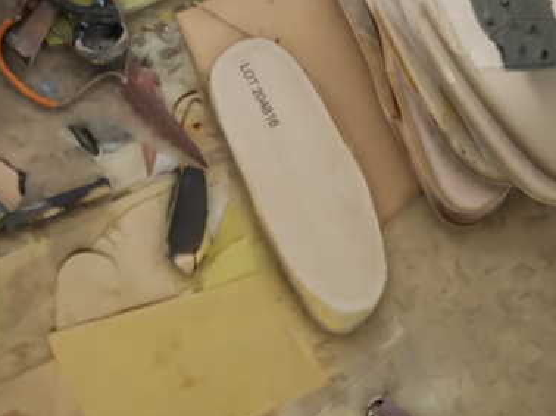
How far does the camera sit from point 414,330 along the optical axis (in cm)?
83.4

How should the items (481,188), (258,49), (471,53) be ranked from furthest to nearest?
1. (258,49)
2. (481,188)
3. (471,53)

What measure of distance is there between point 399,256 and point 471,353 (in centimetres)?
10.0

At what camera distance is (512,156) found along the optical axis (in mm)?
714

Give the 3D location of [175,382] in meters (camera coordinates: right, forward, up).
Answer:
(-0.084, 0.814, -0.143)

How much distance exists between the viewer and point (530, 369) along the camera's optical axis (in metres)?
0.84

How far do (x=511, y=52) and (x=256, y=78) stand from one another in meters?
0.22

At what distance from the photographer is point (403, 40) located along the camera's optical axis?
2.415ft

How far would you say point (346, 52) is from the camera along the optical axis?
845 millimetres

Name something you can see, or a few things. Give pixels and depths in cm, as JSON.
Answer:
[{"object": "beige sole", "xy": [333, 197], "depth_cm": 81.3}]

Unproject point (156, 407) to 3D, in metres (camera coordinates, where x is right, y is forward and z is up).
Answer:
(-0.099, 0.811, -0.163)

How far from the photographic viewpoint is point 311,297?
802mm

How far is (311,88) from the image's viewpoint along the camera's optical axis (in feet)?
2.67

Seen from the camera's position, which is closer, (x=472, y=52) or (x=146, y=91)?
(x=472, y=52)

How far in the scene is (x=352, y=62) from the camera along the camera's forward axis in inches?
33.25

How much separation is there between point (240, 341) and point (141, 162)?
0.17 metres

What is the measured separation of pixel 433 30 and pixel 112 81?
0.28 m

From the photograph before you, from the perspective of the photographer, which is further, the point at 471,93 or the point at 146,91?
the point at 146,91
